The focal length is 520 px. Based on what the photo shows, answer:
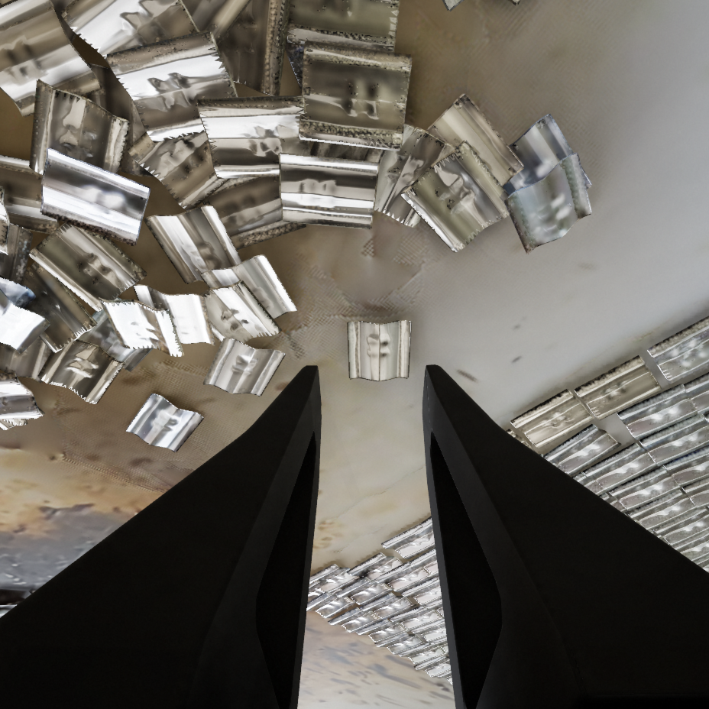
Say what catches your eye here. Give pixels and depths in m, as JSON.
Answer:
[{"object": "silver clip", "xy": [464, 178], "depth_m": 0.094}]

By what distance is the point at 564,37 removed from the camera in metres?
0.087

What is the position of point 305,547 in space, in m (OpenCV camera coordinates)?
(-0.009, 0.036, 0.098)

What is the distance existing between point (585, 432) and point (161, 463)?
12.3 centimetres

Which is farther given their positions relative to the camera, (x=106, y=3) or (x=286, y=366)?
(x=286, y=366)

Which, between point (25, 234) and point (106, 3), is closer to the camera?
point (106, 3)

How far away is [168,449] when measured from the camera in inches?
5.99

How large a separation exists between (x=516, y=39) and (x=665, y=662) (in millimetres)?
91

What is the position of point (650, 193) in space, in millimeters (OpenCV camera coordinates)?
(60, -33, 103)

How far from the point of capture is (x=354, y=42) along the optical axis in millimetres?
85

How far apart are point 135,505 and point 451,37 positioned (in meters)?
0.156

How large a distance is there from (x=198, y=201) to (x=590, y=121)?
0.250ft

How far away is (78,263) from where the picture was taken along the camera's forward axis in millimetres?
112

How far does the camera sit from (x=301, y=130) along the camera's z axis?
0.088 metres

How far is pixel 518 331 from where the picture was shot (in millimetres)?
125

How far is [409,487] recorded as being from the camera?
0.162 m

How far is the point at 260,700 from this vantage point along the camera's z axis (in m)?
0.065

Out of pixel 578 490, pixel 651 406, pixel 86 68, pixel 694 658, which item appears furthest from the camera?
pixel 651 406
